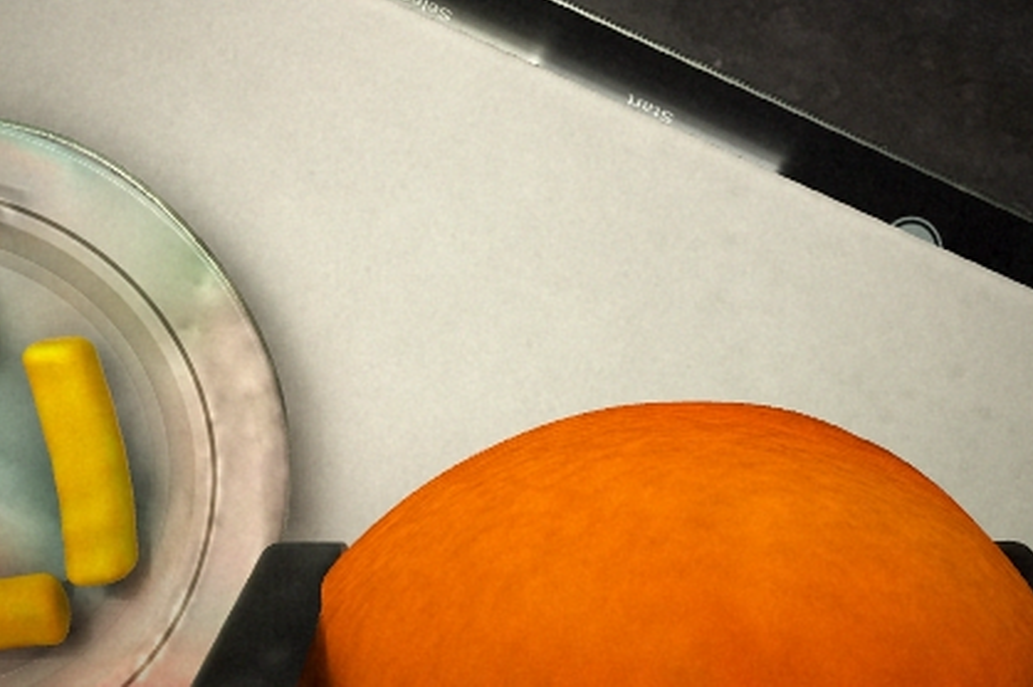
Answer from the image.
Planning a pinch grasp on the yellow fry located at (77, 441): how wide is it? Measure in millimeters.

16 millimeters

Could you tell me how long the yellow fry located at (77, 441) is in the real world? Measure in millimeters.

53 millimeters

